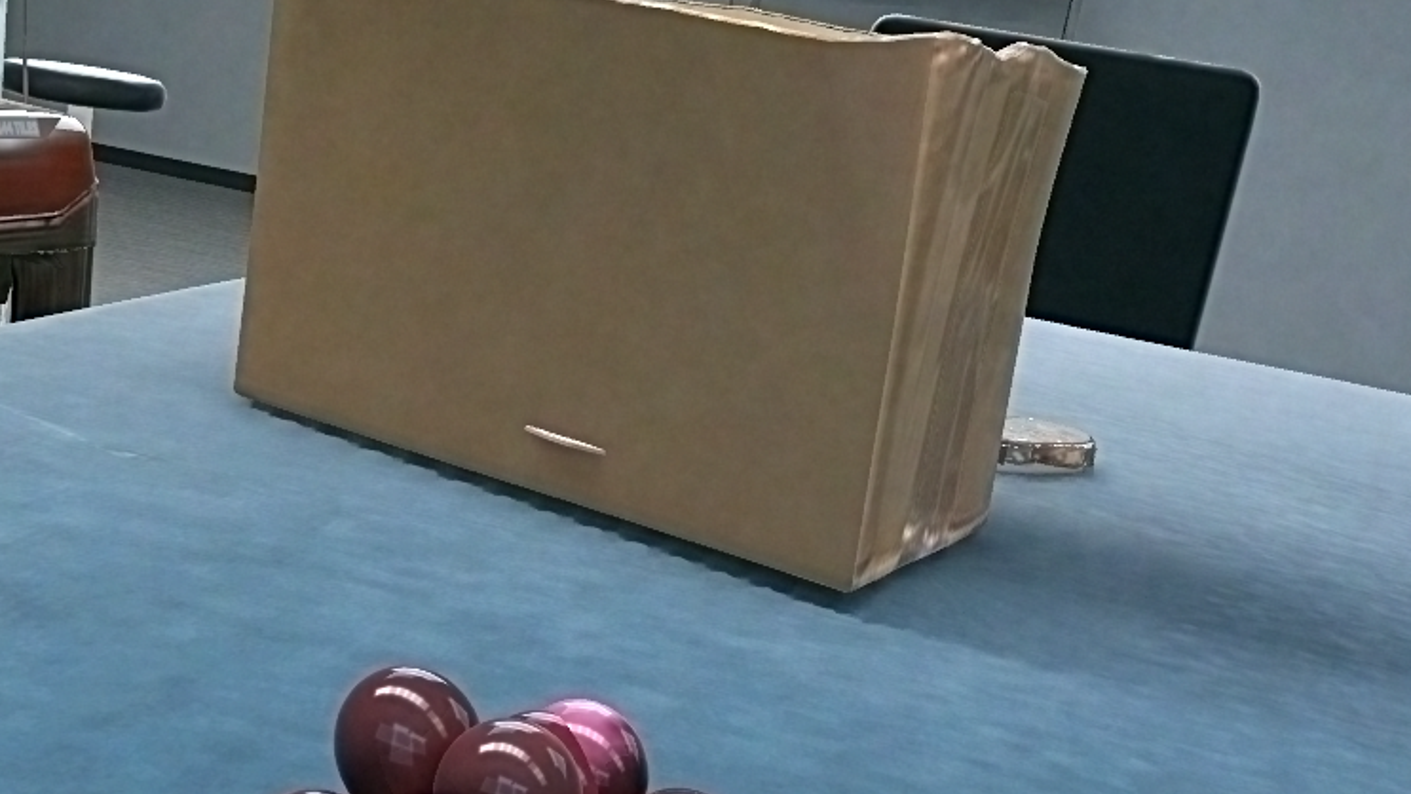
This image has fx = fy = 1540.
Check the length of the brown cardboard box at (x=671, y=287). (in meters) 0.255
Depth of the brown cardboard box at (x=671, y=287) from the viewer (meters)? 0.440
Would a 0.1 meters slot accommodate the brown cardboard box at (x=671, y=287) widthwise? no
